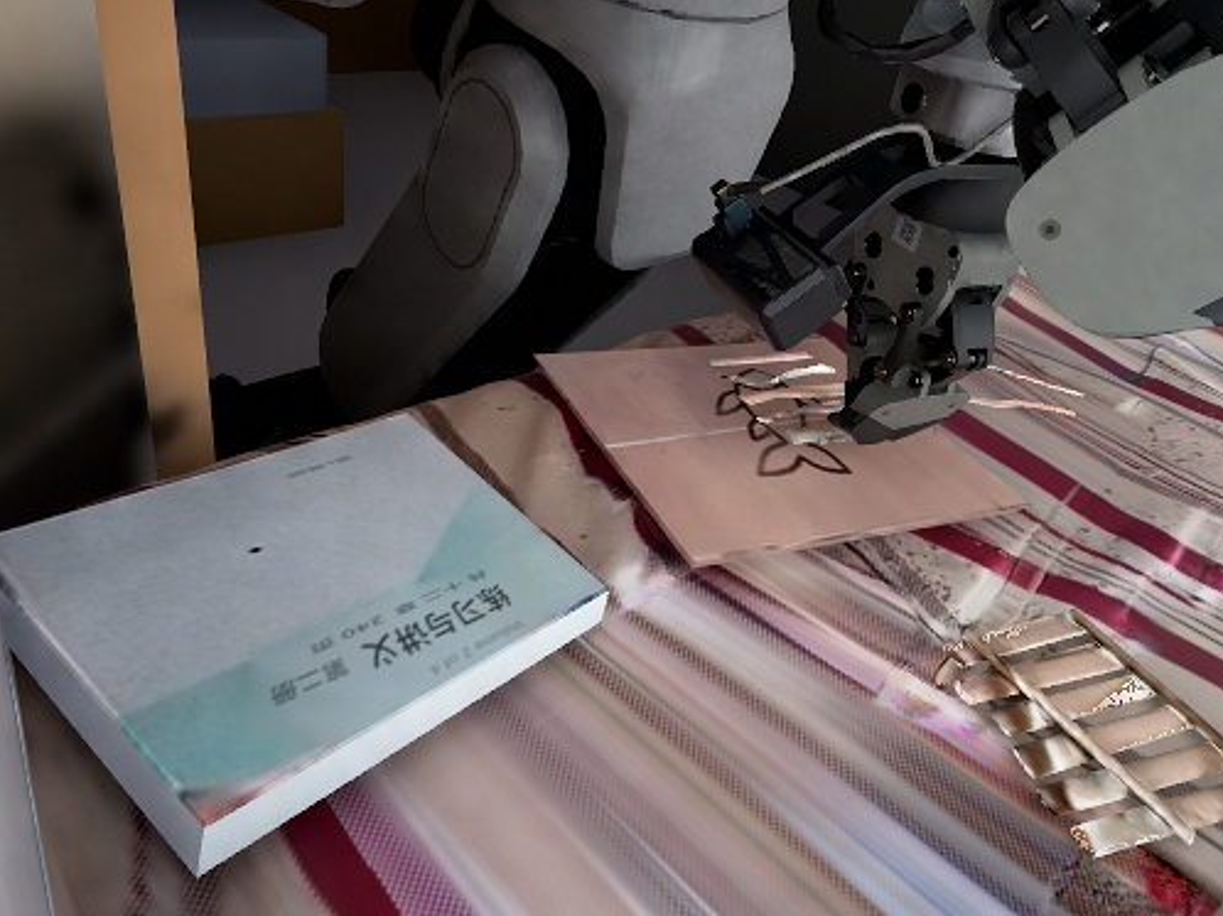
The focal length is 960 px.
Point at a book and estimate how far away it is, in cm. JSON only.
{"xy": [293, 661], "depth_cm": 31.9}
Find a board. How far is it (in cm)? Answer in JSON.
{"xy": [688, 418], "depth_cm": 51.5}
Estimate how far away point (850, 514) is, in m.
0.46
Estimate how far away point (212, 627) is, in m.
0.33
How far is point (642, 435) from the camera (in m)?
0.49
